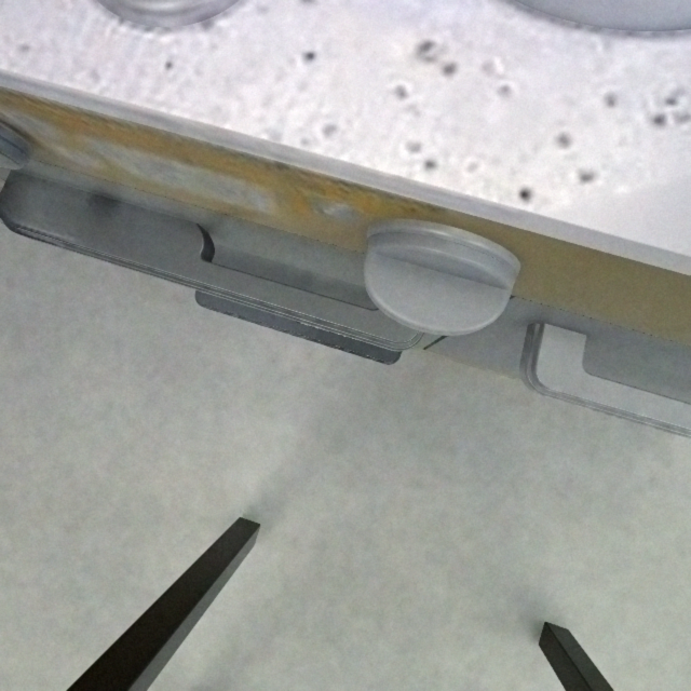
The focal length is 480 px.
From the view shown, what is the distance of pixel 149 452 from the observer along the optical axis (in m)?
0.73

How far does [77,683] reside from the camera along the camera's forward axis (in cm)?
32.4

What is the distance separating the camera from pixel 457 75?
11.2cm

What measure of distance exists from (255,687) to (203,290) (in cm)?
68.8

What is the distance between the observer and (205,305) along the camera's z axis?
537mm

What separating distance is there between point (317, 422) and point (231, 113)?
62.2cm

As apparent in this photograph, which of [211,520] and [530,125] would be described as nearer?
[530,125]

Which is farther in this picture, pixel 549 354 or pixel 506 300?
pixel 549 354

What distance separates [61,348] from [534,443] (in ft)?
2.42

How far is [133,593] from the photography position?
0.71 metres

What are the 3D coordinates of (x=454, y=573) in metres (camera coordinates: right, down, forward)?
(0.156, 0.328, 0.685)

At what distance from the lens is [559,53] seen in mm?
111

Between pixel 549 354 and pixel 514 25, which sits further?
pixel 549 354

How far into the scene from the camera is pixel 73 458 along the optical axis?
73.6 centimetres

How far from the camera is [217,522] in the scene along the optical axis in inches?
28.09

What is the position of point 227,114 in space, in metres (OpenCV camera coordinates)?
(-0.029, -0.056, 0.115)

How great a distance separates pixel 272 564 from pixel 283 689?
0.18 metres

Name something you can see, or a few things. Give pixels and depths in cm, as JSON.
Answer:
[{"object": "panel knob", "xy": [451, 303], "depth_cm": 16.1}]
